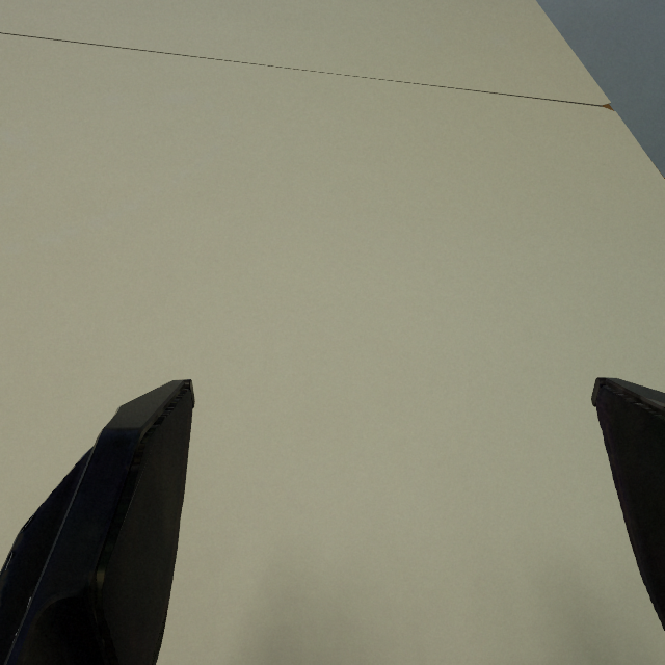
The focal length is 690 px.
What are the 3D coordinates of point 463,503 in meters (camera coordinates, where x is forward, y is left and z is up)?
(0.232, -0.044, -0.058)

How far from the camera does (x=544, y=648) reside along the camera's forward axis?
7.76 inches

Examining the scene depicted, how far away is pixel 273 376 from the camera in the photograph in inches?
10.50

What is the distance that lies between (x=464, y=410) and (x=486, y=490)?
0.122 ft

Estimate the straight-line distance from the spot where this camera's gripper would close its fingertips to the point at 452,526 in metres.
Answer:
0.116

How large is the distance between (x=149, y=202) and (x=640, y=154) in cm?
33.2

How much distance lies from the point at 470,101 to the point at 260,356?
1.057ft

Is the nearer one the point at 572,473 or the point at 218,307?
the point at 572,473

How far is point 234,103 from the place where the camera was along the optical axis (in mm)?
454

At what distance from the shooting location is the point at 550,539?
22.5 centimetres

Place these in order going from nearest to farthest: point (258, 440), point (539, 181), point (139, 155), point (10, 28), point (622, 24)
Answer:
point (258, 440) → point (139, 155) → point (539, 181) → point (10, 28) → point (622, 24)

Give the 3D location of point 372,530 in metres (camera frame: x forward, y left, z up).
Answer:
(0.220, -0.013, -0.063)

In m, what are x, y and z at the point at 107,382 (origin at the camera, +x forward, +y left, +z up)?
(0.254, 0.083, -0.019)

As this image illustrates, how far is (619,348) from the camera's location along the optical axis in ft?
1.005

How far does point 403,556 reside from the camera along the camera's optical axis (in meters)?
0.214

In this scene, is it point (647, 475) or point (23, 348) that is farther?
point (23, 348)

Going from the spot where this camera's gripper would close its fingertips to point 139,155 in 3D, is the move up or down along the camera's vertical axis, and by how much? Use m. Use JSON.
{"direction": "up", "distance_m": 0.109}

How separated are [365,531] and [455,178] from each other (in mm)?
255

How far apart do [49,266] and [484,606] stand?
224mm

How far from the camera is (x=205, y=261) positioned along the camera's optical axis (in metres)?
0.318

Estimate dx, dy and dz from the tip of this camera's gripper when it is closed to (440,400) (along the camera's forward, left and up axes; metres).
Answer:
(0.142, -0.031, -0.017)

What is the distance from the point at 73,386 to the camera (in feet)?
0.822

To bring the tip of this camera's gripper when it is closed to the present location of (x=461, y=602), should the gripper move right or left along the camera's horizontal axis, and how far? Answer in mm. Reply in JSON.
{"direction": "right", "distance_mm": 27}

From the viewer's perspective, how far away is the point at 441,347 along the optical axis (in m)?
0.292

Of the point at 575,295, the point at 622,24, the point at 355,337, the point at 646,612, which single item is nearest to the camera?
the point at 646,612

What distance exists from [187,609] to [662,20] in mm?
1578

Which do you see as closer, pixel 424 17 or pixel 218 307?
pixel 218 307
